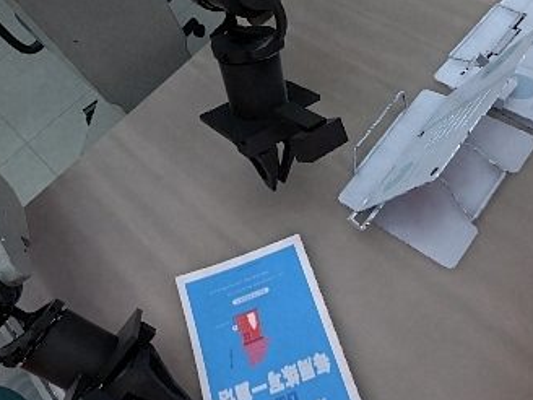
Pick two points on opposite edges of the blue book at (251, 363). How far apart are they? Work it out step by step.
True span ≈ 15.6 cm
Edge pixels: (200, 383), (336, 332)
Apparent span = √((336 − 200)² + (383 − 332)²) = 145 px
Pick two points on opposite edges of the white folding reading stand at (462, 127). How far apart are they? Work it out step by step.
True span ≈ 16.5 cm
Edge pixels: (416, 97), (521, 167)
Apparent span = √((521 − 416)² + (167 − 97)²) = 126 px
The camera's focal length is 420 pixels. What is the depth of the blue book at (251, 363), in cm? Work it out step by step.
Distance = focal length × true span / apparent span = 420 × 15.6 / 145 = 45.2 cm
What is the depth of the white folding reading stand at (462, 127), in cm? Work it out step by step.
Distance = focal length × true span / apparent span = 420 × 16.5 / 126 = 55.0 cm
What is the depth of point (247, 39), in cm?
38.0
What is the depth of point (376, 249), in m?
0.50
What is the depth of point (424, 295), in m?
0.47
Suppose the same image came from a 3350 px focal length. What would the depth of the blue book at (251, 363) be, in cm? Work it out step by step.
Distance = focal length × true span / apparent span = 3350 × 15.6 / 145 = 360.4 cm
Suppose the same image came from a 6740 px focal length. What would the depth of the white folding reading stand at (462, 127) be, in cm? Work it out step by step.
Distance = focal length × true span / apparent span = 6740 × 16.5 / 126 = 882.6 cm
